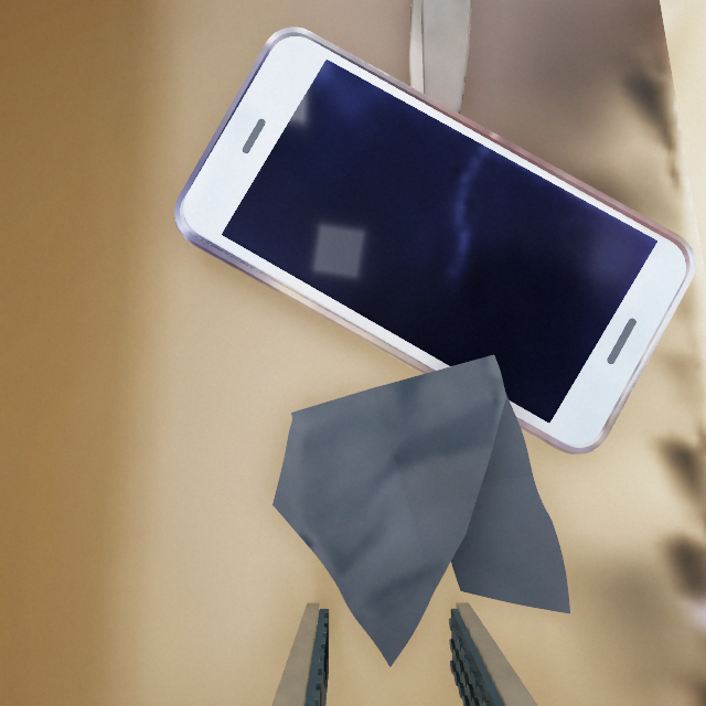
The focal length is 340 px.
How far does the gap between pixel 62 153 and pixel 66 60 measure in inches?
1.64

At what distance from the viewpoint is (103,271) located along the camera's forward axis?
13.0 cm

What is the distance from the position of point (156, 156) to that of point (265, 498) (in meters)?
0.139

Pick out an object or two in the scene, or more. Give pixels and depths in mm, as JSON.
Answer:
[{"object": "mobile phone", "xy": [449, 267], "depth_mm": 112}]

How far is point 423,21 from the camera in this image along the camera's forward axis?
131 mm

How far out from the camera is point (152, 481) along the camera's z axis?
0.399ft

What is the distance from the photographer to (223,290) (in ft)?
0.424

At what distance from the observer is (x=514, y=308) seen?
112 mm

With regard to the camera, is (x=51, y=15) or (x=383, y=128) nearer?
(x=383, y=128)

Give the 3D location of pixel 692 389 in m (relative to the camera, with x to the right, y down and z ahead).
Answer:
(0.124, 0.014, 0.125)

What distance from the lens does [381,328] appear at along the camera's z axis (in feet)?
0.367

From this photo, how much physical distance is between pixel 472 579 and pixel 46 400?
0.539ft

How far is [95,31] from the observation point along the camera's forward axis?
142 mm

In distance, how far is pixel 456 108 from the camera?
0.127 meters

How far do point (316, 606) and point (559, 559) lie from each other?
7.7 cm

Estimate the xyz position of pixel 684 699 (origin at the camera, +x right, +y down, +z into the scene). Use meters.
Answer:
(0.110, 0.116, 0.113)

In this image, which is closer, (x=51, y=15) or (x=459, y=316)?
(x=459, y=316)
